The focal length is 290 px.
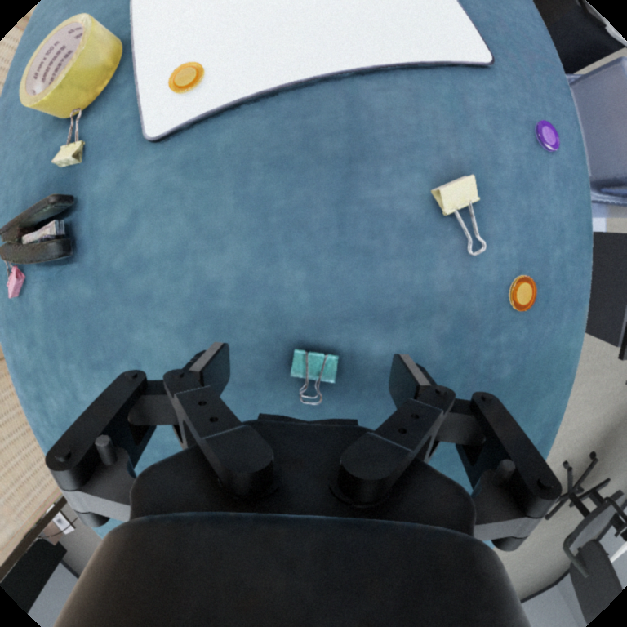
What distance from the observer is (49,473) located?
542mm

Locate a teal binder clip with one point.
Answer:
[321, 367]

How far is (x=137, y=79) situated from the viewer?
14.9cm

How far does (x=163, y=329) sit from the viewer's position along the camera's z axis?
205 mm

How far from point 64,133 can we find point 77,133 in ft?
0.095

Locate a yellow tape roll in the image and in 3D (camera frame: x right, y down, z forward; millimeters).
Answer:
(84, 90), at (-198, -193, 135)

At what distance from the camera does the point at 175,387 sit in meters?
0.091

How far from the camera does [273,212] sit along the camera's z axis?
184 millimetres

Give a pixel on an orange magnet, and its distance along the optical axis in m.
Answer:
(184, 76), 0.145 m

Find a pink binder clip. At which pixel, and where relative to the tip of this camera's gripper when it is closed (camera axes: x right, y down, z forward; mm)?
(14, 284), offset (-315, -56, 31)

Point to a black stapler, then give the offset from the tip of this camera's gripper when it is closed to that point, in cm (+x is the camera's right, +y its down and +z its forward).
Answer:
(20, 245), offset (-27.3, -9.0, 1.1)

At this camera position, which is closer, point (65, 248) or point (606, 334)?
point (65, 248)

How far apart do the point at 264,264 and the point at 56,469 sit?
16.9cm

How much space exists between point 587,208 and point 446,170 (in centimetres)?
16.8

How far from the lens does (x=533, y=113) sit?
155 mm

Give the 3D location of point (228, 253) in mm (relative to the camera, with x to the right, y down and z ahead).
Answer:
(-59, -42, 191)

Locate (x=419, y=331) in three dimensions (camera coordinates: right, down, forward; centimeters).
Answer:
(7.8, 1.3, 20.2)

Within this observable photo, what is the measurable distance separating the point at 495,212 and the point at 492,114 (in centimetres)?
8.5

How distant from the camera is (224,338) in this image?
206mm

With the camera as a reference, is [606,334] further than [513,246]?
Yes

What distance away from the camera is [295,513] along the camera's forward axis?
4.9 cm

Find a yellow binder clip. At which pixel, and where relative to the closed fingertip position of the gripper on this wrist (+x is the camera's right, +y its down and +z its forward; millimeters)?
(463, 193), offset (105, -109, 17)
